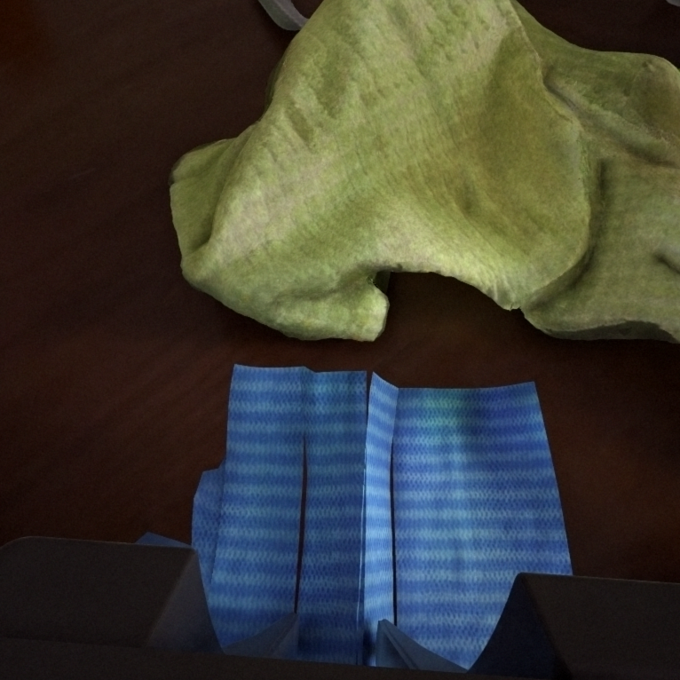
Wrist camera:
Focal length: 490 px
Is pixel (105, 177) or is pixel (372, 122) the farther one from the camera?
pixel (105, 177)
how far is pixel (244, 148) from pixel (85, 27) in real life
23.8 cm
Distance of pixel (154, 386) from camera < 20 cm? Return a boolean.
false
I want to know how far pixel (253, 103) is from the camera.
32.9 cm
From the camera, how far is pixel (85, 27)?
35.7 cm
